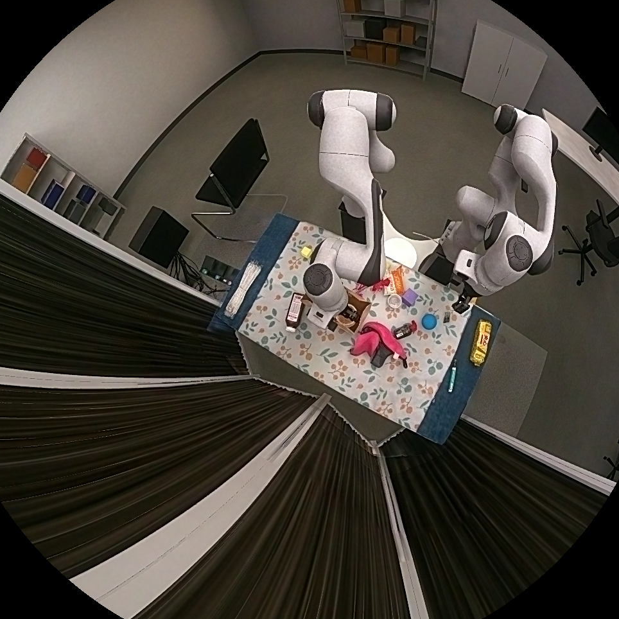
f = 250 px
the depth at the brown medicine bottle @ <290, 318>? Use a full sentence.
The z-distance from the camera to the brown medicine bottle @ <290, 318> is 1.005 meters.
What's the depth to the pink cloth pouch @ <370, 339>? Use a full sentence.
The estimated depth of the pink cloth pouch @ <370, 339> from the camera is 0.879 meters.
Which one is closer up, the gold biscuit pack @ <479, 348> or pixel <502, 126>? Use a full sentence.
Comparing the gold biscuit pack @ <479, 348> with pixel <502, 126>, the nearer to the camera is pixel <502, 126>.
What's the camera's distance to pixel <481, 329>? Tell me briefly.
The picture puts pixel <481, 329> at a depth of 0.858 meters.
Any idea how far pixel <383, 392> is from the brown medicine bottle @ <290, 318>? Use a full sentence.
The 3D distance between pixel <383, 392> and the brown medicine bottle @ <290, 318> comes to 0.479 meters.
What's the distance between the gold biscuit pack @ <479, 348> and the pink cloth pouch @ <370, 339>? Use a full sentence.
The actual distance between the gold biscuit pack @ <479, 348> and the pink cloth pouch @ <370, 339> is close to 0.478 meters.
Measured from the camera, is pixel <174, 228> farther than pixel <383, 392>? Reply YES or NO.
YES
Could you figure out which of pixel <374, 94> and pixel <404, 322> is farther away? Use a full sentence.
Between pixel <374, 94> and pixel <404, 322>, the greater distance from the camera belongs to pixel <404, 322>.
